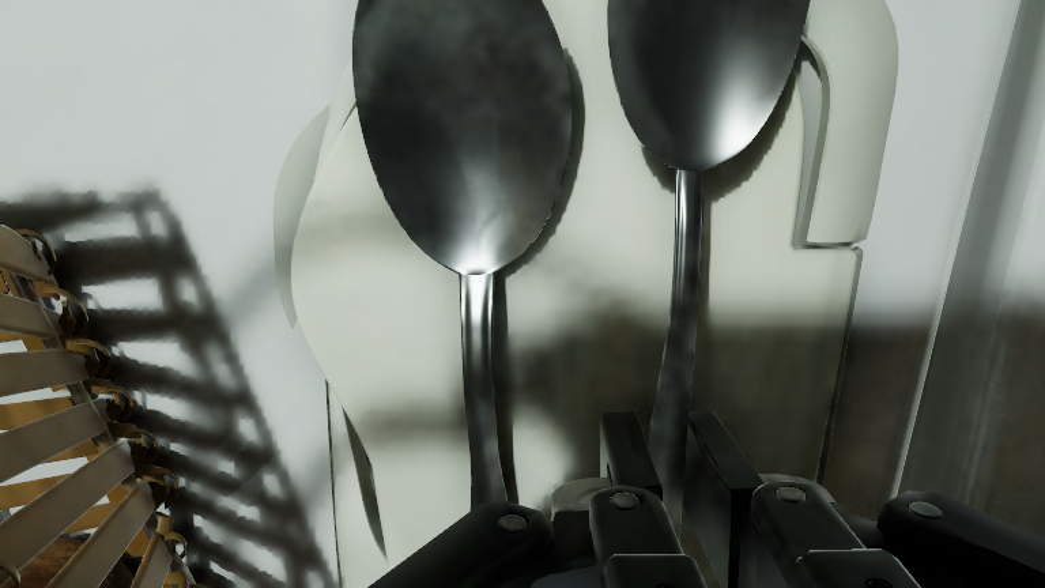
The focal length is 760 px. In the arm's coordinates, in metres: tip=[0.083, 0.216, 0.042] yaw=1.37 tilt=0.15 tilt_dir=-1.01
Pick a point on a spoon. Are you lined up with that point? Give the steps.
Spoon: pixel (471, 125)
Spot straight below the gripper: (652, 415)
Error right in the picture ≈ -0.041 m
Error up in the picture ≈ 0.069 m
Picture right, in the arm's axes = (cos(yaw), sin(yaw)) = (cos(1.37), sin(1.37)) = (0.199, 0.980)
Picture up, in the arm's axes = (-sin(yaw), cos(yaw)) = (-0.980, 0.199)
Move = error right × picture right + error up × picture up = -0.041 × (0.199, 0.980) + 0.069 × (-0.980, 0.199) = (-0.076, -0.026) m
New position = tip + move = (0.083, 0.216) + (-0.076, -0.026) = (0.007, 0.190) m
Length of the move = √((-0.076)² + (-0.026)²) = 0.080 m
Lined up (within 0.02 m)? 0.080 ≥ 0.02, so no
